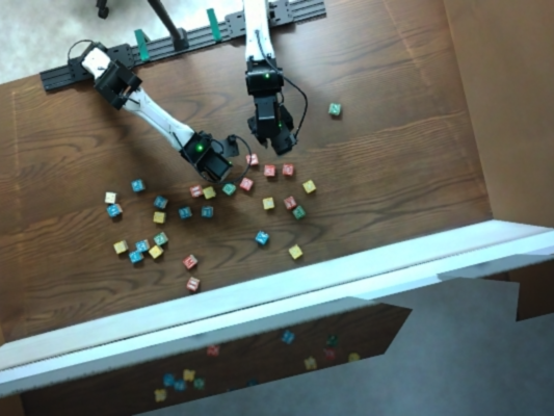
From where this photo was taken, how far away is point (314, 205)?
1.63 m.
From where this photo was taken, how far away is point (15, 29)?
2.34 m.
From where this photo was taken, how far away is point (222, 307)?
1.35 m.
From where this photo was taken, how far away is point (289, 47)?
1.61 m.
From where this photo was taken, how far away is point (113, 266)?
1.65 m.
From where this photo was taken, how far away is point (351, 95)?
1.62 m.
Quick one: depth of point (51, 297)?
1.65 m.
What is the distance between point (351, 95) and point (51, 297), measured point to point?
1.15 m.
